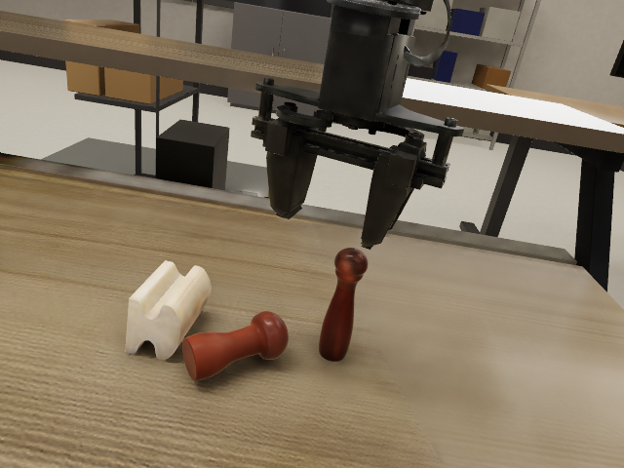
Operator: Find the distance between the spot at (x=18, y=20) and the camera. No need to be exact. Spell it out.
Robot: Forty-eight centimetres.
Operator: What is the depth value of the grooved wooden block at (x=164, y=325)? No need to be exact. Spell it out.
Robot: Twenty-five centimetres.
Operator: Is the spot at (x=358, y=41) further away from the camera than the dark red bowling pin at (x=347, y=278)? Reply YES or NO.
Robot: NO.
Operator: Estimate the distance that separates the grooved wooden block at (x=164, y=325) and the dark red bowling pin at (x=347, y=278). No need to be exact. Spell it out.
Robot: Ten centimetres.
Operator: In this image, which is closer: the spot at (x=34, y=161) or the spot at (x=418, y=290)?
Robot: The spot at (x=418, y=290).
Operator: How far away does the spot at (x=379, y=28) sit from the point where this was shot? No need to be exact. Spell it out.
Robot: Nineteen centimetres.
